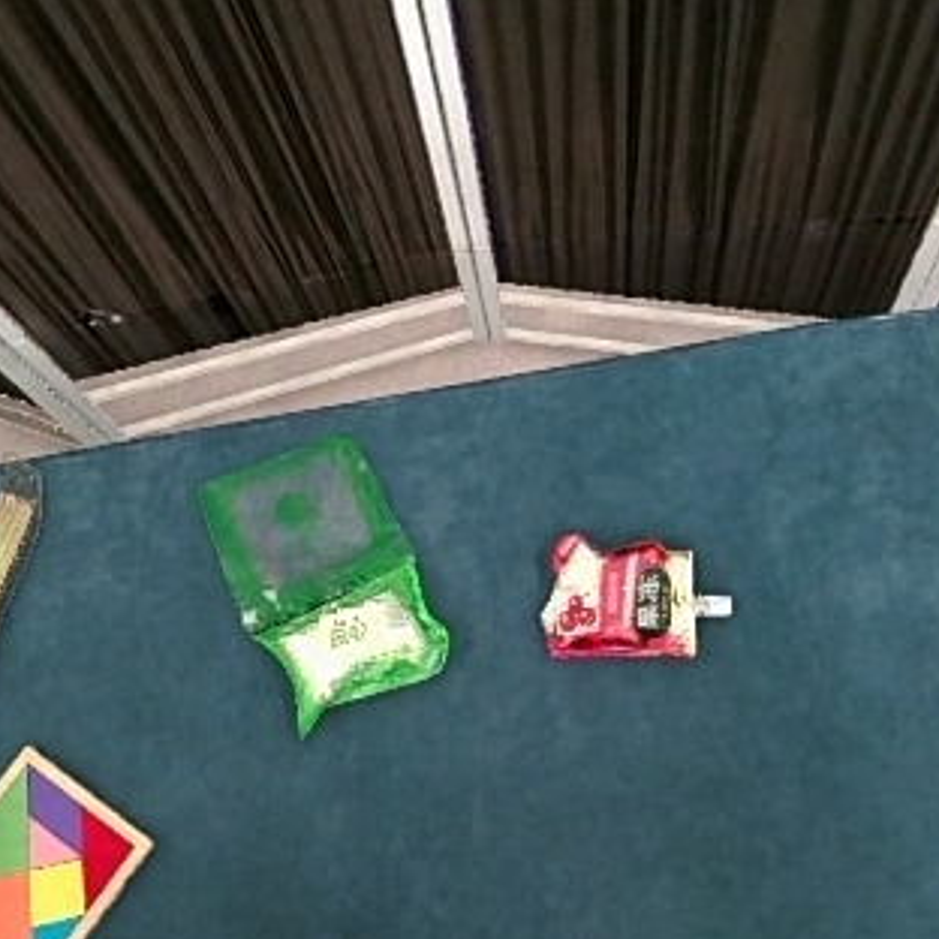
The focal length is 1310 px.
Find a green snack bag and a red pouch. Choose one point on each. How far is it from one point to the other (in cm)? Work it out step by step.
Green snack bag: pixel (311, 534), depth ≈ 99.5 cm
Red pouch: pixel (636, 609), depth ≈ 94.5 cm
Offset in the image plane ≈ 25.0 cm
Depth offset = 99.5 - 94.5 = 5.0 cm
Distance = √(offset in the image plane² + depth offset²) = √(25.0² + 5.0²) = 25.5 cm
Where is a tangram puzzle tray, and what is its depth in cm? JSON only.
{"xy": [97, 808], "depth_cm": 91.3}
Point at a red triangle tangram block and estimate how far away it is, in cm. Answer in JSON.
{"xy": [115, 850], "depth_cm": 90.1}
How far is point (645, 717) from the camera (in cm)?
94.1
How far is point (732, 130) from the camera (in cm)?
130.7
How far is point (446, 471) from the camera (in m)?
1.02
